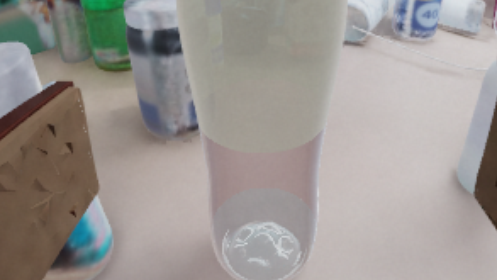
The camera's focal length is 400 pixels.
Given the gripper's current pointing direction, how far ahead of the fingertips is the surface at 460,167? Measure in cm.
16.7 cm
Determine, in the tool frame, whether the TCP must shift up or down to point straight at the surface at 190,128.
down
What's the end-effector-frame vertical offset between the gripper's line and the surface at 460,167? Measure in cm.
down 10.6 cm
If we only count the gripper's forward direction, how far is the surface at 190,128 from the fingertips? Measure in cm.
21.2 cm
